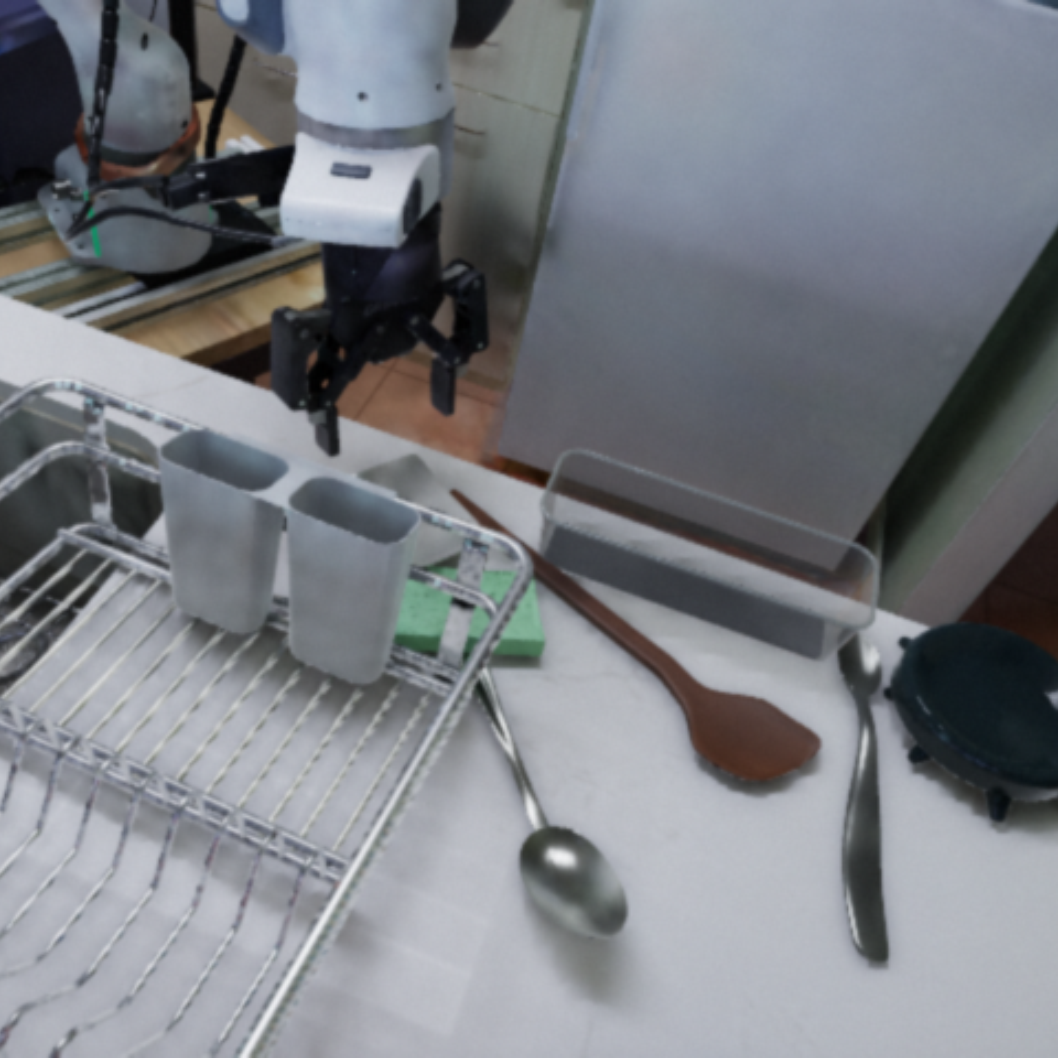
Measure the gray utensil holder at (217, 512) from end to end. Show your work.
True size ≈ 15.0 cm
Opposite edges: (163, 507), (403, 598)
Size in the image = √((403 − 163)² + (598 − 507)²) = 257 px
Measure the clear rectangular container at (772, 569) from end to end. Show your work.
True size ≈ 23.9 cm
Opposite edges: (540, 500), (874, 616)
Size in the image = √((874 − 540)² + (616 − 500)²) = 354 px
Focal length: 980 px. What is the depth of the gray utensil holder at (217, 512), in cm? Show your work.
Distance from the camera = focal length × true size ÷ size in the image = 980 × 15.0 ÷ 257 = 57.2 cm
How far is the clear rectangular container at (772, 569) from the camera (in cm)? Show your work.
Distance from the camera = focal length × true size ÷ size in the image = 980 × 23.9 ÷ 354 = 66.2 cm
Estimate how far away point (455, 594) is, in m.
0.571
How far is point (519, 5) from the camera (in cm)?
165.3
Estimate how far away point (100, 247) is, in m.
1.099
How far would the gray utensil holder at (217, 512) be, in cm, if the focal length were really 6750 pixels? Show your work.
Distance from the camera = focal length × true size ÷ size in the image = 6750 × 15.0 ÷ 257 = 394.0 cm
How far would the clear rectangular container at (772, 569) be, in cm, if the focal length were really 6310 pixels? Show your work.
Distance from the camera = focal length × true size ÷ size in the image = 6310 × 23.9 ÷ 354 = 426.0 cm
